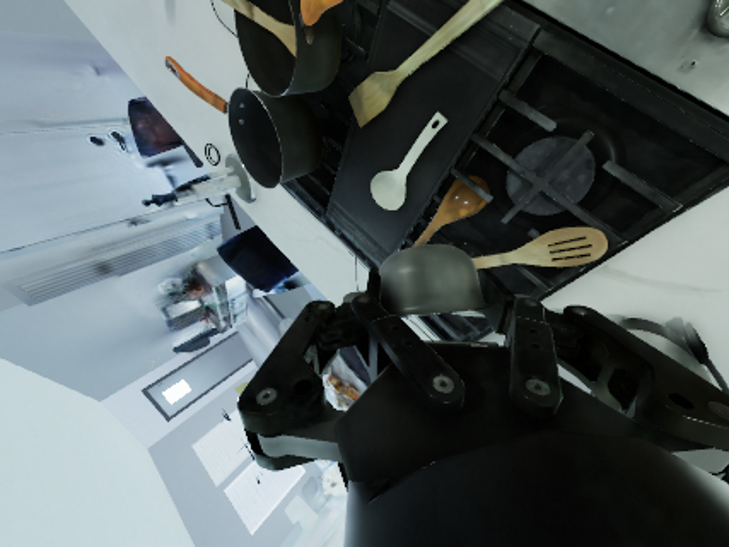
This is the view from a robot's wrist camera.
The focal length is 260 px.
What is the distance between the camera and the point at column 466, row 132?
40.4 cm
In three-dimensional space, how far apart are the wooden spatula @ column 367, row 101 and the black griddle plate @ column 484, row 48?
20.6 cm
Which is farther from the spot the photo was taken from, the wooden spatula @ column 367, row 101 or the slotted wooden turner @ column 536, row 257?
the wooden spatula
